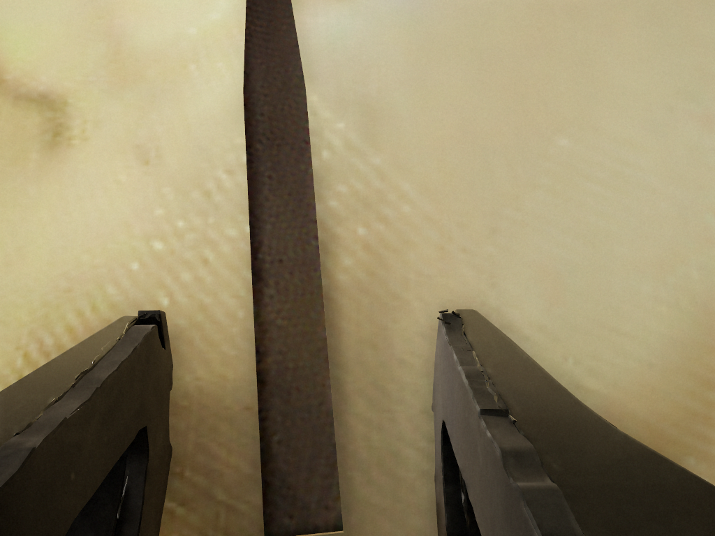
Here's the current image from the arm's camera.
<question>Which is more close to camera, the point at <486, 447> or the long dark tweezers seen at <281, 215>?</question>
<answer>point at <486, 447></answer>
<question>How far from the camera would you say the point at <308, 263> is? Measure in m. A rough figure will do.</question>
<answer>0.10</answer>
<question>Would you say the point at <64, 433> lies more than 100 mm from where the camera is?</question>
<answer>Nope</answer>
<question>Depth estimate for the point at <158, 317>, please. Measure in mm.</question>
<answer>93</answer>
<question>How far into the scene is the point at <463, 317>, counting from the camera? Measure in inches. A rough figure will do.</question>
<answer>4</answer>
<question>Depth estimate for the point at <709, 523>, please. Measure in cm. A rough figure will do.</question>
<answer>5</answer>
